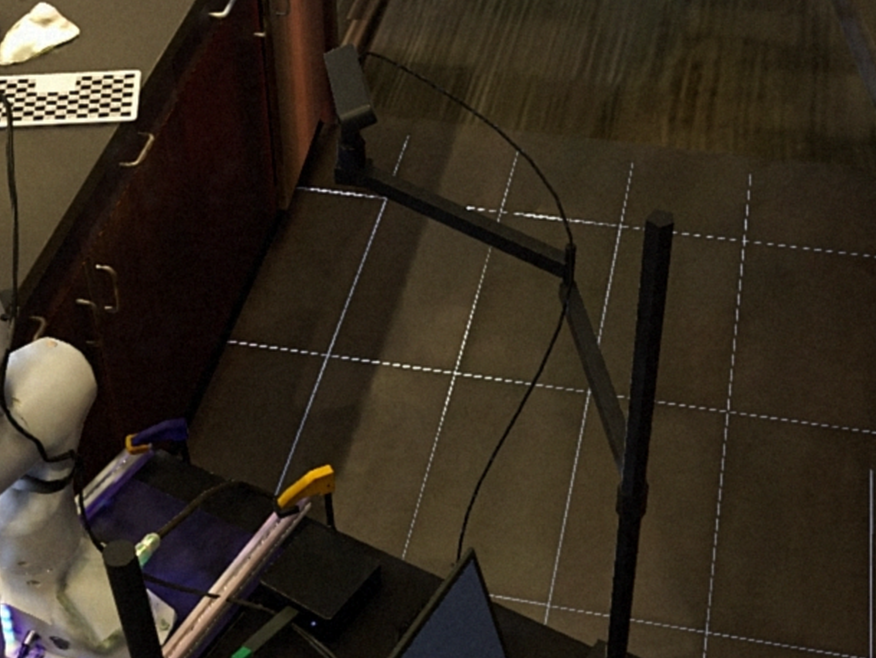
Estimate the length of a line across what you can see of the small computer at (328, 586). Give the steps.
Physical size ≈ 12.6 cm
Opposite edges: (278, 557), (363, 607)
Size in the image = √((363 - 278)² + (607 - 557)²) = 99 px
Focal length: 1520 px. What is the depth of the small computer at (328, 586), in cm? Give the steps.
Depth = focal length · physical size / size in the image = 1520 · 12.6 / 99 = 193.5 cm
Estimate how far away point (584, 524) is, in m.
3.12
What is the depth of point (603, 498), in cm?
316.4
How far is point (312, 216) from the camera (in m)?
3.88
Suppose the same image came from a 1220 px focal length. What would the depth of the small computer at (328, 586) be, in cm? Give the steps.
Depth = focal length · physical size / size in the image = 1220 · 12.6 / 99 = 155.3 cm
